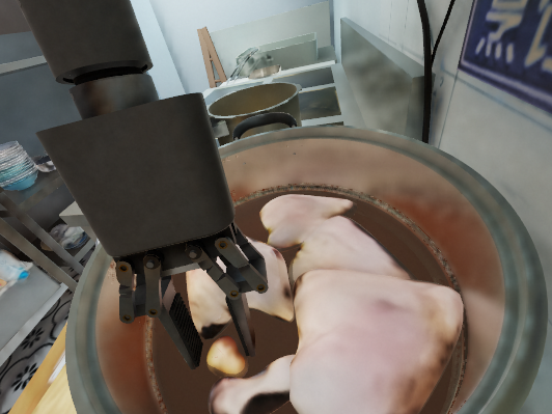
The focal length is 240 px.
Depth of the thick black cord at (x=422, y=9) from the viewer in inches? around 11.4 in
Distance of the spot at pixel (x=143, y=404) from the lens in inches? around 6.3 in
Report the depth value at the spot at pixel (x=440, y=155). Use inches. around 8.2 in
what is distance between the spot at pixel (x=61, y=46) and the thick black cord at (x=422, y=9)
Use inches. around 14.7 in
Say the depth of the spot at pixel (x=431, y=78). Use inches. around 11.1 in
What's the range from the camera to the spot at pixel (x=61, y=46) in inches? around 3.7 in
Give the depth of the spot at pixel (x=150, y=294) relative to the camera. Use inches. around 6.4 in
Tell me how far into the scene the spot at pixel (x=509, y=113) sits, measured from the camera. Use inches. around 7.4 in
